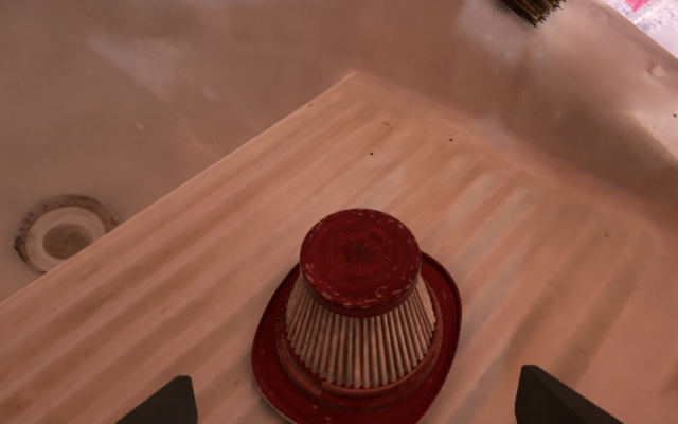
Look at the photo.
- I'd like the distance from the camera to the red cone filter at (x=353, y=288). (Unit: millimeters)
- 170 mm.
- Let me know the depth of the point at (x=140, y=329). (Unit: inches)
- 9.3 in.
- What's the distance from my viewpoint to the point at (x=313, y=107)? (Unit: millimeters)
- 351 mm.
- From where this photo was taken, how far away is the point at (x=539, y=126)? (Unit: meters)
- 0.316 m.
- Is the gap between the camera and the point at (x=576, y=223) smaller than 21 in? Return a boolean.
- True
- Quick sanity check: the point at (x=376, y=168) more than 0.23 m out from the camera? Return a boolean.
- True
